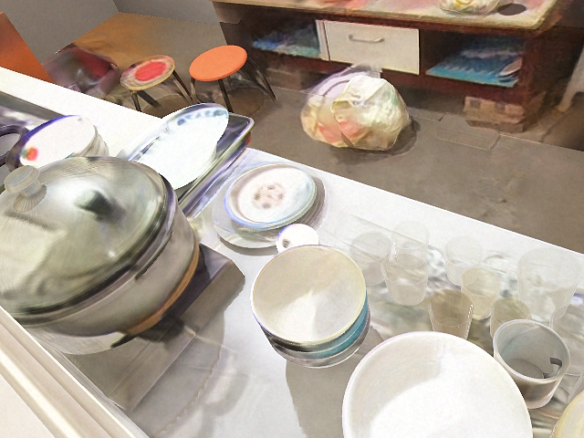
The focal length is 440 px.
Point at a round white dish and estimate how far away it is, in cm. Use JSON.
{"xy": [284, 193], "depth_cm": 90.4}
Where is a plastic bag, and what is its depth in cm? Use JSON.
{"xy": [368, 117], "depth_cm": 188.9}
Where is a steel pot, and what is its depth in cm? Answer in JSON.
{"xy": [173, 256], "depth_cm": 68.6}
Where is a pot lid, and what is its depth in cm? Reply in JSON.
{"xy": [72, 234], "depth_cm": 59.2}
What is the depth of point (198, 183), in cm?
95.2
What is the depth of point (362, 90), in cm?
191.2
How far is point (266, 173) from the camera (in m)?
0.937
